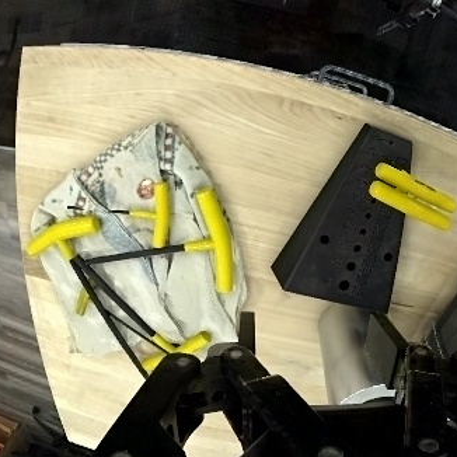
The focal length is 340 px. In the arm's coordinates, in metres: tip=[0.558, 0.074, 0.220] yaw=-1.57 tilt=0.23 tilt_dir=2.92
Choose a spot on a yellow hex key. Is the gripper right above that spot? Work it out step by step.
Yellow hex key: pixel (223, 241)
Where the gripper would land: (291, 193)
Offset right in the image ≈ -0.071 m
Offset up in the image ≈ -0.052 m
Image right, in the arm's axes = (cos(yaw), sin(yaw)) = (cos(-1.57), sin(-1.57)) = (0.001, -1.000)
Image up, in the arm's axes = (-sin(yaw), cos(yaw)) = (1.000, 0.001)
Move = offset right * image right + offset up * image up = -0.071 * (0.001, -1.000) + (-0.052) * (1.000, 0.001) = (-0.052, 0.071) m
Target = tip + move = (0.558, 0.074) + (-0.052, 0.071) = (0.506, 0.145) m
Length of the move = sqrt((-0.052)^2 + 0.071^2) = 0.088 m
Lined up (within 0.02 m)? 0.088 >= 0.02, so no
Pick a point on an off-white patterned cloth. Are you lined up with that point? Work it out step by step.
Off-white patterned cloth: pixel (159, 286)
Where the gripper would land: (291, 193)
Offset right in the image ≈ -0.152 m
Offset up in the image ≈ -0.115 m
Image right, in the arm's axes = (cos(yaw), sin(yaw)) = (cos(-1.57), sin(-1.57)) = (0.001, -1.000)
Image up, in the arm's axes = (-sin(yaw), cos(yaw)) = (1.000, 0.001)
Move = offset right * image right + offset up * image up = -0.152 * (0.001, -1.000) + (-0.115) * (1.000, 0.001) = (-0.115, 0.152) m
Target = tip + move = (0.558, 0.074) + (-0.115, 0.152) = (0.443, 0.226) m
Length of the move = sqrt((-0.115)^2 + 0.152^2) = 0.191 m
Lined up (within 0.02 m)? 0.191 >= 0.02, so no
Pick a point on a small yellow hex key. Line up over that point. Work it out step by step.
Small yellow hex key: pixel (159, 188)
Where the gripper would land: (291, 193)
Offset right in the image ≈ -0.140 m
Offset up in the image ≈ 0.008 m
Image right, in the arm's axes = (cos(yaw), sin(yaw)) = (cos(-1.57), sin(-1.57)) = (0.001, -1.000)
Image up, in the arm's axes = (-sin(yaw), cos(yaw)) = (1.000, 0.001)
Move = offset right * image right + offset up * image up = -0.140 * (0.001, -1.000) + 0.008 * (1.000, 0.001) = (0.008, 0.140) m
Target = tip + move = (0.558, 0.074) + (0.008, 0.140) = (0.566, 0.214) m
Length of the move = sqrt(0.008^2 + 0.140^2) = 0.140 m
Already lined up (within 0.02 m)? 0.140 >= 0.02, so no
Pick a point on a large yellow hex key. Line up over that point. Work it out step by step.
Large yellow hex key: pixel (79, 229)
Where the gripper would land: (291, 193)
Offset right in the image ≈ -0.244 m
Offset up in the image ≈ -0.039 m
Image right, in the arm's axes = (cos(yaw), sin(yaw)) = (cos(-1.57), sin(-1.57)) = (0.001, -1.000)
Image up, in the arm's axes = (-sin(yaw), cos(yaw)) = (1.000, 0.001)
Move = offset right * image right + offset up * image up = -0.244 * (0.001, -1.000) + (-0.039) * (1.000, 0.001) = (-0.039, 0.244) m
Target = tip + move = (0.558, 0.074) + (-0.039, 0.244) = (0.519, 0.318) m
Length of the move = sqrt((-0.039)^2 + 0.244^2) = 0.247 m
Already lined up (within 0.02 m)? 0.247 >= 0.02, so no
